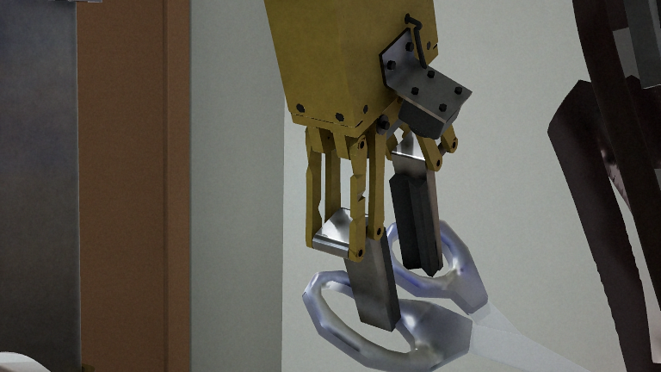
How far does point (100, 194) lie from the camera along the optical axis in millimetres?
2544

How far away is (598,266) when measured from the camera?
1.225 metres

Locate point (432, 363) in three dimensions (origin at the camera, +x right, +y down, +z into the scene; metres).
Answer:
(0.057, 0.100, 0.624)

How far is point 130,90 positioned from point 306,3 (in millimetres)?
2112

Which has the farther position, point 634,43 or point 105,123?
point 105,123

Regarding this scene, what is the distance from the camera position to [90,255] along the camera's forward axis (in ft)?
8.364

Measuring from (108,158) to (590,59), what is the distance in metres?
1.576

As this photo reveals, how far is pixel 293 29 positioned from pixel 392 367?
0.211 metres

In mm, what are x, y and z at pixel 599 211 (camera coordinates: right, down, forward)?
(297, 28, 1226)

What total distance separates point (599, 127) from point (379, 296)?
732 mm

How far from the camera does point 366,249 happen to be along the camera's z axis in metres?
0.589

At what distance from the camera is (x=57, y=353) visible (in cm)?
95.1

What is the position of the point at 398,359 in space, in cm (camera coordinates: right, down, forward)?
(3.8, 9.7, 62.0)

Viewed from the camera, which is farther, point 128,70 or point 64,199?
point 128,70

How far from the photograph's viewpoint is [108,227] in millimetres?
2568

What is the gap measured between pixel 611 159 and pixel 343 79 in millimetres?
821

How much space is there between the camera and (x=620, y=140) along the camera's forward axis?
1.177 metres

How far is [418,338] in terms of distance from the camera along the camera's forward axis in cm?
63.2

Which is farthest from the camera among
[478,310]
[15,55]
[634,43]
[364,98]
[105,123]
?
[105,123]

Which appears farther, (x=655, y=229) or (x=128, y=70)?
(x=128, y=70)

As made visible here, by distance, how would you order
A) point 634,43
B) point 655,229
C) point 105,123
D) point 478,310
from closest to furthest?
point 478,310, point 634,43, point 655,229, point 105,123

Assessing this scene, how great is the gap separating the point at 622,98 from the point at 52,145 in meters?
0.598

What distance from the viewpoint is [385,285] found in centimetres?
60.8
